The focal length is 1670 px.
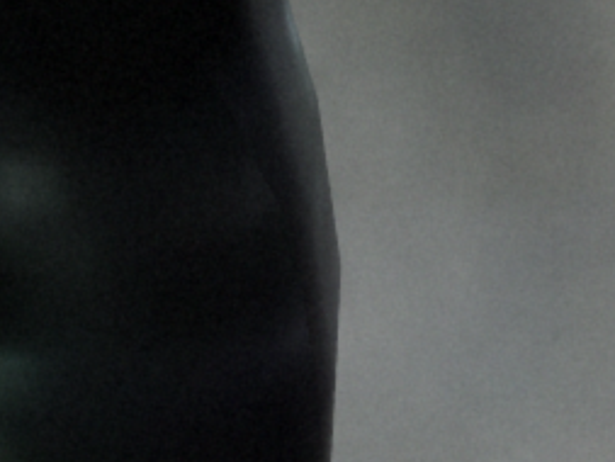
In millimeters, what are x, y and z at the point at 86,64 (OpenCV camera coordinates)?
(-12, -9, 91)

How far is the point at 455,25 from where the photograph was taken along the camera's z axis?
0.163 metres

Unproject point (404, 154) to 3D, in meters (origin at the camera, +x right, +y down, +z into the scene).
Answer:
(0.010, -0.008, 0.173)

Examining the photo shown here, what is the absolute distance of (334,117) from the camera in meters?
0.170

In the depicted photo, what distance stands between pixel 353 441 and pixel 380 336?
0.73 inches

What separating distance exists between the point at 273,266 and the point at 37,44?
0.021 metres

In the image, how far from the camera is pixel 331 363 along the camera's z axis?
0.113m

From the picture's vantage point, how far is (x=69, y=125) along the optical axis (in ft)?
0.307

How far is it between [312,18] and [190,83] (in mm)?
71

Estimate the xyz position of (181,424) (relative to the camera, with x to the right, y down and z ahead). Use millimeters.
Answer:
(-8, 13, 109)

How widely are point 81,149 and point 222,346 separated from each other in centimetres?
1.7

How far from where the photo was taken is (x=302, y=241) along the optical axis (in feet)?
0.341

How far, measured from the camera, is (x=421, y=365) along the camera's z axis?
195 mm

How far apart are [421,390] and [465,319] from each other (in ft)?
0.042

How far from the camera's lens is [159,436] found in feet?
0.360

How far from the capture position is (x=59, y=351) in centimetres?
10.5

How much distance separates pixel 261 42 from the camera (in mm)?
97
